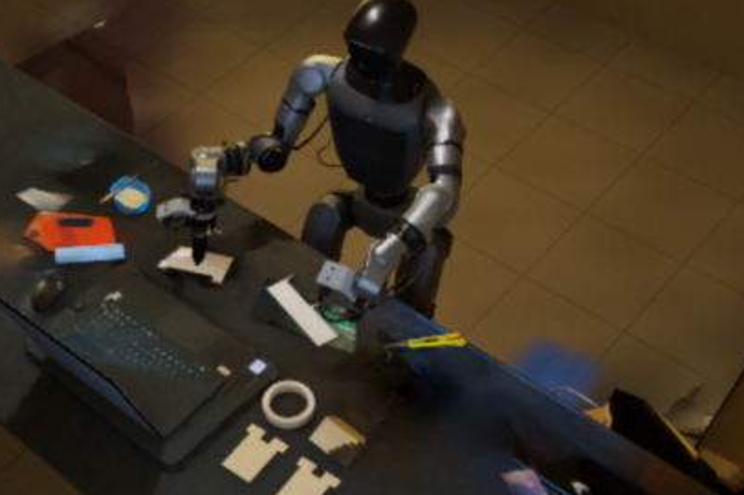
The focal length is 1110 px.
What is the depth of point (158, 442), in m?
2.034
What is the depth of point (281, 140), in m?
2.232
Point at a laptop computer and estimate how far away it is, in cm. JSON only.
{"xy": [153, 354], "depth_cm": 214.9}
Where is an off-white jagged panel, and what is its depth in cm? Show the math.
Pixel: (186, 263)
Endpoints: (164, 256), (230, 271)
Apparent span = √((230 - 164)² + (271 - 256)²) = 68 px
Real span ≈ 14.8 cm
Distance from the camera = focal length · real span / apparent span = 1110 · 14.8 / 68 = 241.6 cm
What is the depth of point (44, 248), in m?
2.381
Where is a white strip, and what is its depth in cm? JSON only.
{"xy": [308, 321], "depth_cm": 220.9}
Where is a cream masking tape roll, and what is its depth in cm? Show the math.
Pixel: (275, 387)
Endpoints: (262, 405), (314, 405)
Apparent span = 314 - 262 = 52 px
Real span ≈ 9.8 cm
Distance from the camera = focal length · real span / apparent span = 1110 · 9.8 / 52 = 209.2 cm
